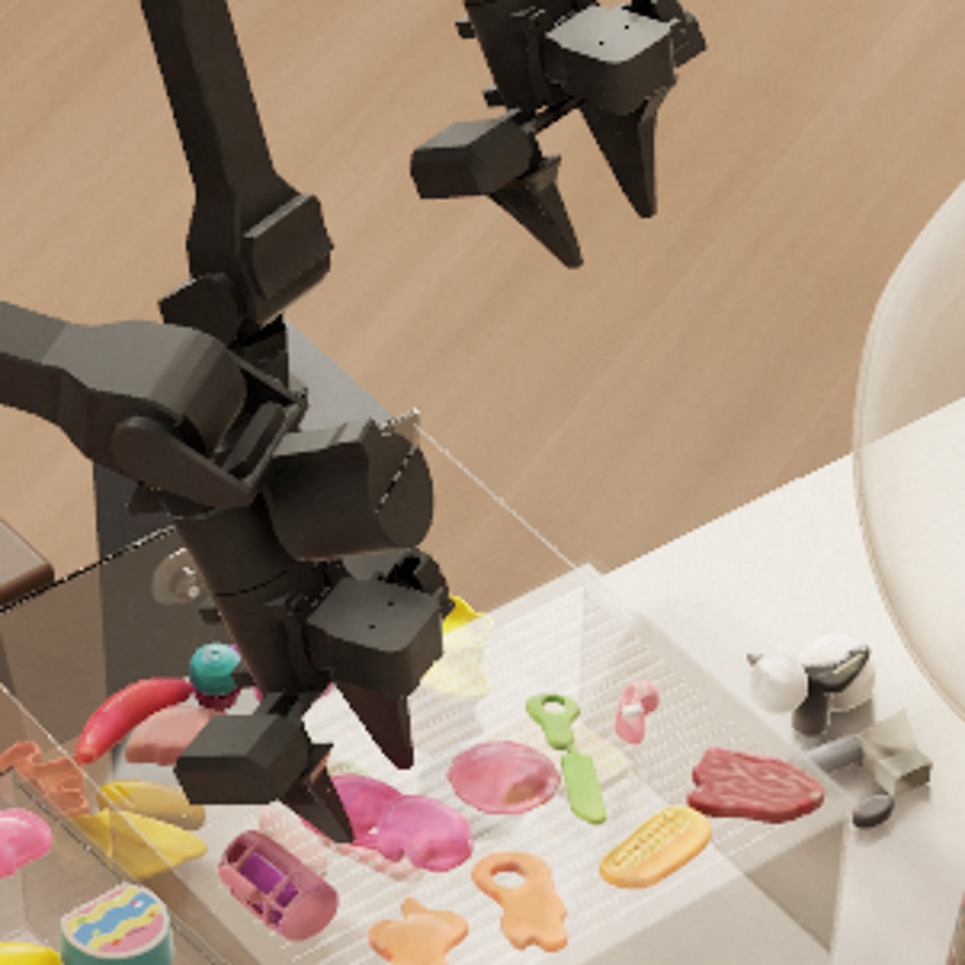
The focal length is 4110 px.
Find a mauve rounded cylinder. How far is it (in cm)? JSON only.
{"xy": [267, 892], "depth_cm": 208.3}
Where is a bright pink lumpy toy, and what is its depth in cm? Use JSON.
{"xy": [447, 838], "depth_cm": 212.5}
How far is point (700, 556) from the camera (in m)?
2.49
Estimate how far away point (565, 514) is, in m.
3.48
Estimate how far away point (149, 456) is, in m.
2.00
